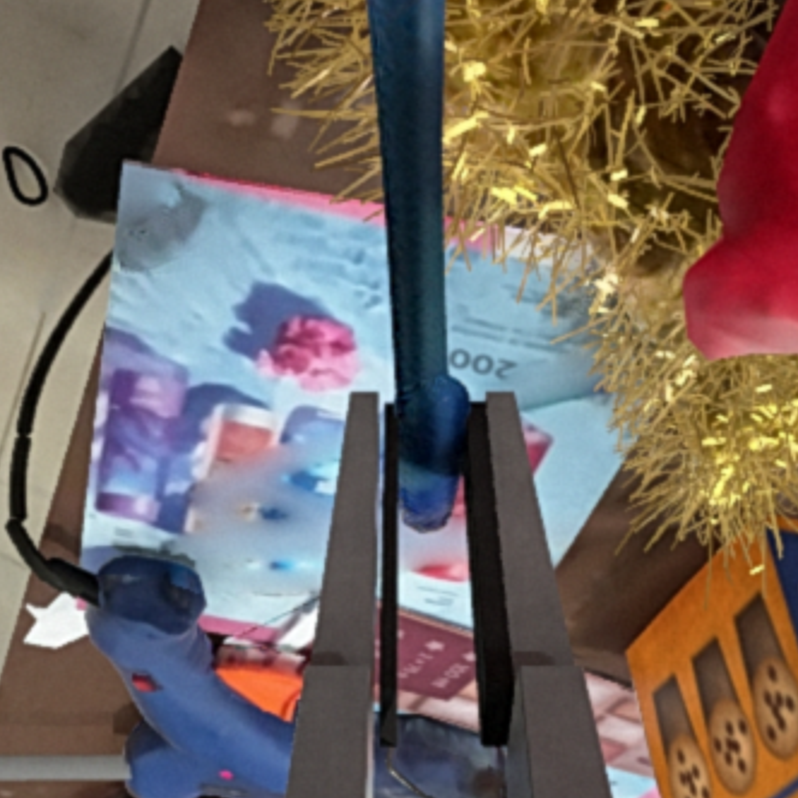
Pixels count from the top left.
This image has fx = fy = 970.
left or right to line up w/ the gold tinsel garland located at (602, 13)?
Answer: Right.
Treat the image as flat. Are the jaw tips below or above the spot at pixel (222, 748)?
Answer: Above.
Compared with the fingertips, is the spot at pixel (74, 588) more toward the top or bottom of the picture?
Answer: Bottom.
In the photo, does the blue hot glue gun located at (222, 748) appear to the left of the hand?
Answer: Yes.
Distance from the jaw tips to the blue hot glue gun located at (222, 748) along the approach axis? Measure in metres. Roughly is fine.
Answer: 0.11 m.
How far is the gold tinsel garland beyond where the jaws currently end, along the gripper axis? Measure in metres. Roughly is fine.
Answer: 0.09 m.
